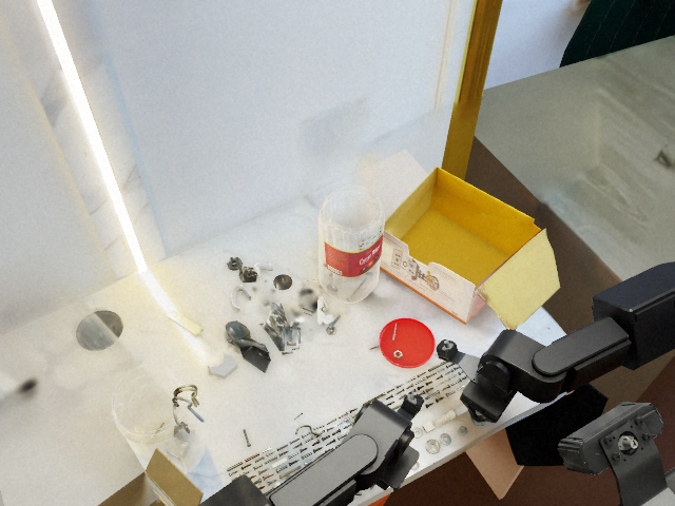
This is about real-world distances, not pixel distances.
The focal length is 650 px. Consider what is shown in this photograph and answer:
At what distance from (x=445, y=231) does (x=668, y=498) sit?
2.804 ft

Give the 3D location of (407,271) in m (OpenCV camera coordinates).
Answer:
(0.137, 0.036, 1.273)

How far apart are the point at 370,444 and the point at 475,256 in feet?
2.051

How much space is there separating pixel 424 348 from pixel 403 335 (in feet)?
0.152

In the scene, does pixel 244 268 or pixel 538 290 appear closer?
pixel 538 290

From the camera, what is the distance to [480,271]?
1.334m

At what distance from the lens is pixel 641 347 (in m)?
0.944

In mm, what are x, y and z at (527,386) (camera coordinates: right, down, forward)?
(273, 191, 935)

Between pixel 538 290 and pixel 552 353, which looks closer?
pixel 552 353

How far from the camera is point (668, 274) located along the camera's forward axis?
0.992m

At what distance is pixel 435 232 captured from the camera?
1397 mm

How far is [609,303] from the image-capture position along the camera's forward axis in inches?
37.93

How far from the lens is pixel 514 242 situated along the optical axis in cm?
133.1

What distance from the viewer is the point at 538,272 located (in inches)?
48.01

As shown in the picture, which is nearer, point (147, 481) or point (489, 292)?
point (147, 481)

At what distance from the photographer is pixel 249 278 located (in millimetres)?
1308

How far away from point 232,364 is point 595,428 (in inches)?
28.62
